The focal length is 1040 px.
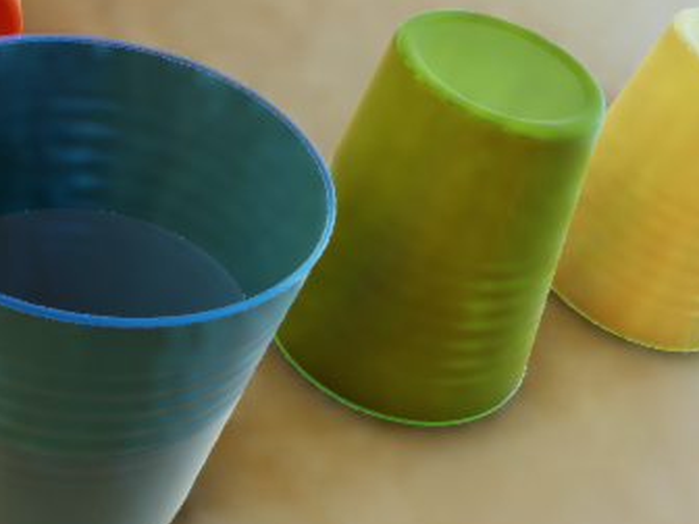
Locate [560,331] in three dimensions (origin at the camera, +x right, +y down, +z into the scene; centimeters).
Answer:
(6.3, 2.1, 30.6)

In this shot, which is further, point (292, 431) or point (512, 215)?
point (292, 431)

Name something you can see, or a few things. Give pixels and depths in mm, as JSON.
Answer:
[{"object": "green plastic cup", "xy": [369, 317], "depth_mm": 248}, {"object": "yellow plastic cup", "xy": [697, 242], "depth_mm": 291}, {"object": "blue plastic cup", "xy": [75, 219], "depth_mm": 218}]

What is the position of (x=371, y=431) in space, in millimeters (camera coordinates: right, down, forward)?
(6, 42, 258)

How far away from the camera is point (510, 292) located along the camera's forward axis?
0.804ft

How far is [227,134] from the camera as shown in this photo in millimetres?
209

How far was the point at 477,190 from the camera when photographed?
22.6 centimetres

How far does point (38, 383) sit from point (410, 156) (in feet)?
0.33

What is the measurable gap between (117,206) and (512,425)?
0.385 feet

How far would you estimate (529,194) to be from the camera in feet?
0.75

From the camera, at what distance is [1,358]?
0.16 meters

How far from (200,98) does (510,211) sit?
7.2 centimetres

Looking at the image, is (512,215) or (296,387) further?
(296,387)

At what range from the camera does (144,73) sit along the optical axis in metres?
0.21

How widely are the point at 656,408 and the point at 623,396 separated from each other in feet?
0.03

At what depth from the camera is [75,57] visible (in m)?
0.20

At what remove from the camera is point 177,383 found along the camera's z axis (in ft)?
0.54
